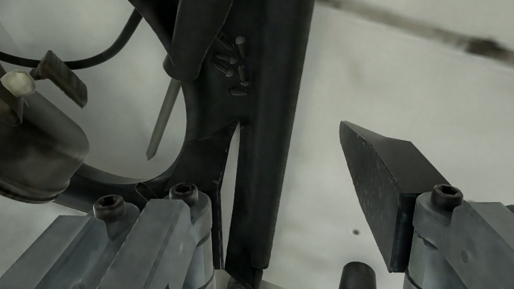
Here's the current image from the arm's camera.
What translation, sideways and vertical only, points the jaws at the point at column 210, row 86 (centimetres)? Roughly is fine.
left by 3, up by 1
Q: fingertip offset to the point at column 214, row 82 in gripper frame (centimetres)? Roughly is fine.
left by 3, up by 1, forward by 3
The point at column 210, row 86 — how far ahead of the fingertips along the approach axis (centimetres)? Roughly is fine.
3
